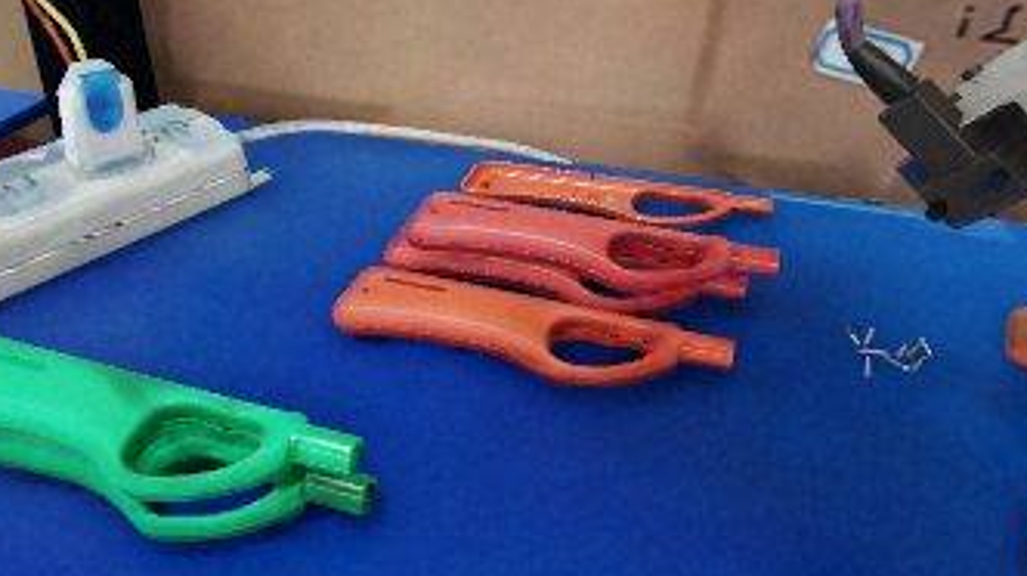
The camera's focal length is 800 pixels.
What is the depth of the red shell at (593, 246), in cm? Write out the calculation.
True size ≈ 13.1 cm
Opposite edges: (411, 217), (726, 268)
Apparent size = sqrt((726 - 411)^2 + (268 - 217)^2) = 319 px
Distance = focal length * true size / apparent size = 800 * 13.1 / 319 = 32.9 cm
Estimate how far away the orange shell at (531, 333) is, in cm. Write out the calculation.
True size ≈ 13.0 cm
Opposite edges: (340, 296), (674, 362)
Apparent size = sqrt((674 - 340)^2 + (362 - 296)^2) = 340 px
Distance = focal length * true size / apparent size = 800 * 13.0 / 340 = 30.6 cm
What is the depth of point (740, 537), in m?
0.239
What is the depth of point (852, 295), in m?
0.339
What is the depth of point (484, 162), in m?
0.432
